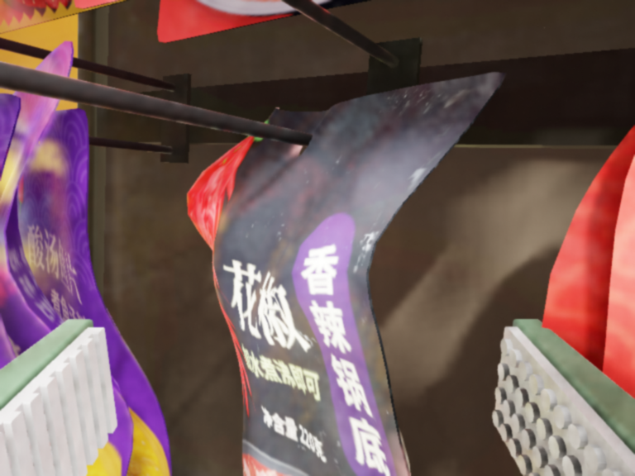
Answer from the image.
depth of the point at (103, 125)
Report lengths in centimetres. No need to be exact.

37cm

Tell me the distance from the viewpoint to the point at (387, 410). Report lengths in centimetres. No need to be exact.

13cm

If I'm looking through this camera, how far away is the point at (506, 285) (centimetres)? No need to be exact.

22cm

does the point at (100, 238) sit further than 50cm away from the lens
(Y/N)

N

